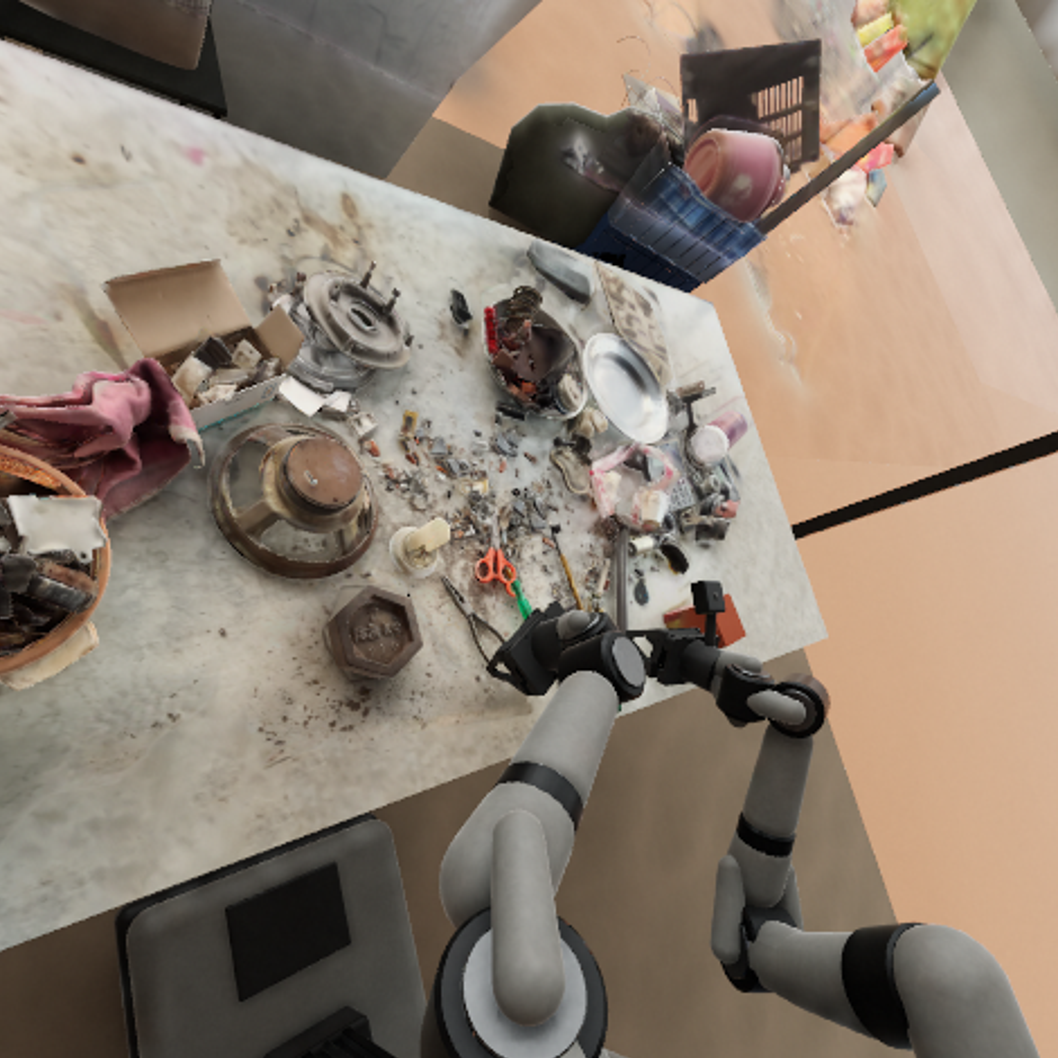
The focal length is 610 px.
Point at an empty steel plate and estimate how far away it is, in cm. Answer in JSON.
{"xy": [642, 419], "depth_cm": 128.5}
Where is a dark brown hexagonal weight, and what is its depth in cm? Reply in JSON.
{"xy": [383, 642], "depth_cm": 73.8}
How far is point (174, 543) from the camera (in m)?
0.659
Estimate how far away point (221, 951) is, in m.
1.035
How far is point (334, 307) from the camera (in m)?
0.855
